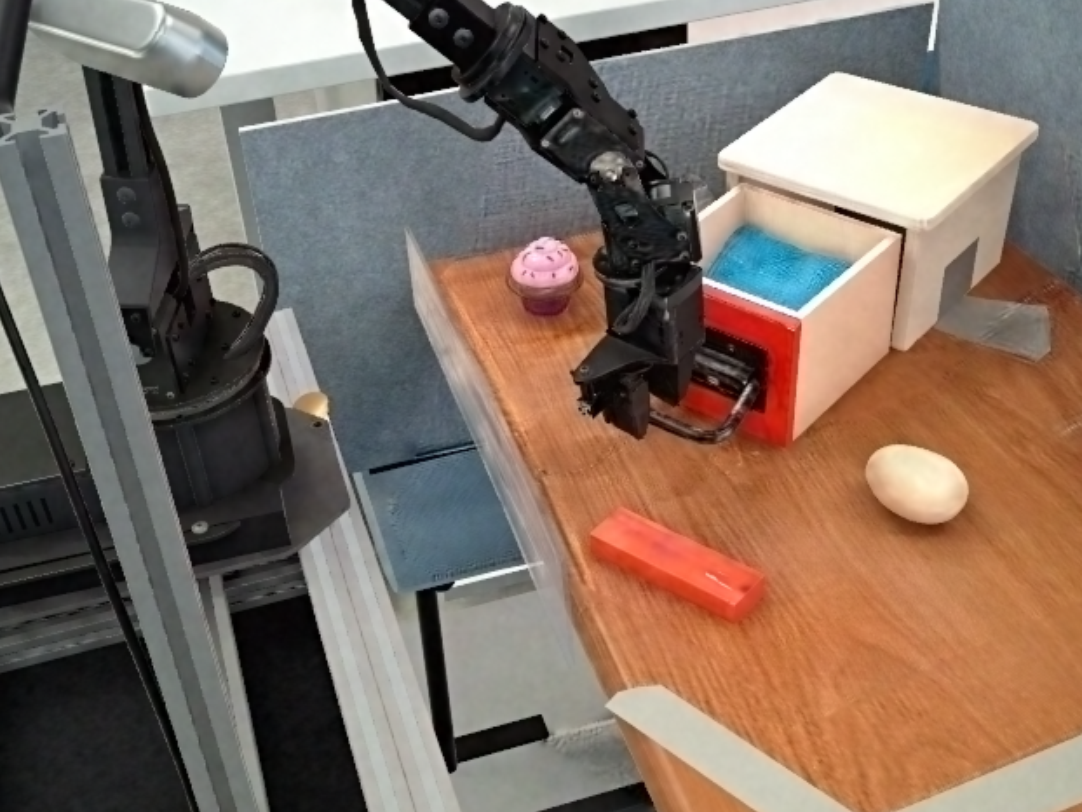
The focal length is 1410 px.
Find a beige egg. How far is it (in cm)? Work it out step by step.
Position in the image: (929, 485)
Endpoints: (869, 460), (963, 506)
Size in pixels = sqrt((963 - 869)**2 + (506 - 460)**2) = 105 px
Physical size ~ 5.5 cm
Depth = focal length * physical size / size in pixels = 1410 * 5.5 / 105 = 73.9 cm
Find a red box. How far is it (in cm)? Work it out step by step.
Position in the image: (716, 581)
Endpoints: (599, 525), (755, 602)
Size in pixels = sqrt((755 - 599)**2 + (602 - 525)**2) = 174 px
Physical size ~ 9.4 cm
Depth = focal length * physical size / size in pixels = 1410 * 9.4 / 174 = 76.2 cm
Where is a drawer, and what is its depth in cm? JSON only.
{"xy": [772, 377], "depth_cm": 79.9}
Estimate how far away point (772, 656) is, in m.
0.69
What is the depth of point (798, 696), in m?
0.67
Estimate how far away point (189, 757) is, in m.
0.50
